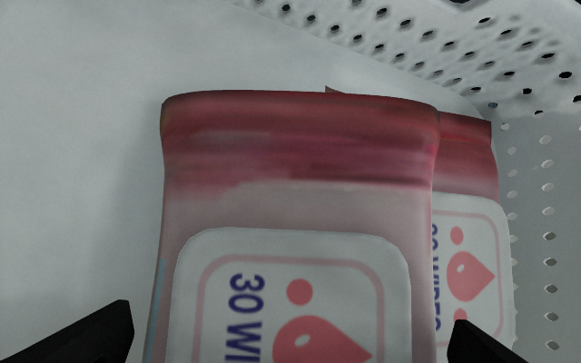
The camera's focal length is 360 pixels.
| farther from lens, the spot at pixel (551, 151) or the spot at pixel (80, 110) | the spot at pixel (551, 151) |
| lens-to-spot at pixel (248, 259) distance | 0.105 m |
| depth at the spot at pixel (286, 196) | 0.111 m |
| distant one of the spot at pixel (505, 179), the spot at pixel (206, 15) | the spot at pixel (505, 179) |
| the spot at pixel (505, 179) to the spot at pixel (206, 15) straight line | 0.169 m |
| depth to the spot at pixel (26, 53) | 0.122 m |
